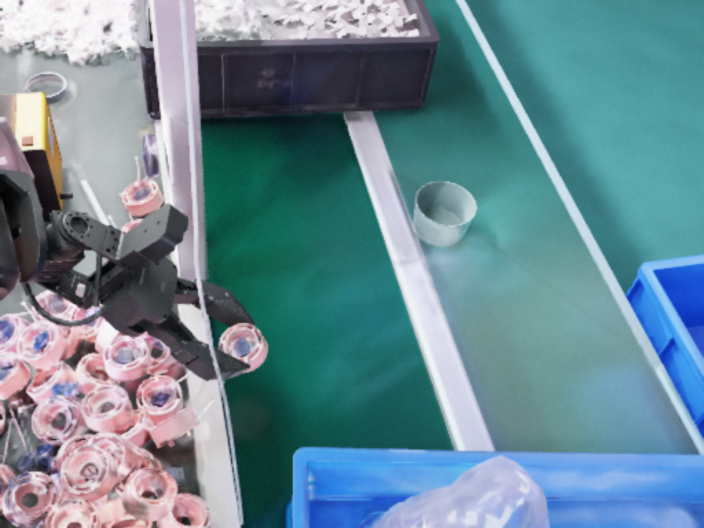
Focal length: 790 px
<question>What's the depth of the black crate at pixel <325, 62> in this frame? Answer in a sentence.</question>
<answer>Its depth is about 130.6 centimeters.</answer>
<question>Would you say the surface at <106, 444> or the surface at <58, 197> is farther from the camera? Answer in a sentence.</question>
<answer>The more distant is the surface at <58, 197>.</answer>
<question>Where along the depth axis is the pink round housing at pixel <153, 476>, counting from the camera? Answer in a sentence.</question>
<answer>It's roughly 87.5 centimeters from the lens.</answer>
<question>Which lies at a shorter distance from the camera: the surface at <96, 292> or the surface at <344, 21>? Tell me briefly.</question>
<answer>The surface at <96, 292>, by the look of it.</answer>
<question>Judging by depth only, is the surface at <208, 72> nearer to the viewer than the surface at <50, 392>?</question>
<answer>no</answer>
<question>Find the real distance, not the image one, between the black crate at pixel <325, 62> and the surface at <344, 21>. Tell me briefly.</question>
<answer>Straight line: 8.6 centimeters.</answer>
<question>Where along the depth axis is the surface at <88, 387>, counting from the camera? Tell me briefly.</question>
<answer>Close to 96.3 centimeters.</answer>
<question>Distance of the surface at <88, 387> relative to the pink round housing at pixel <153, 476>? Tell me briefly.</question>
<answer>Roughly 15.9 centimeters in a straight line.</answer>
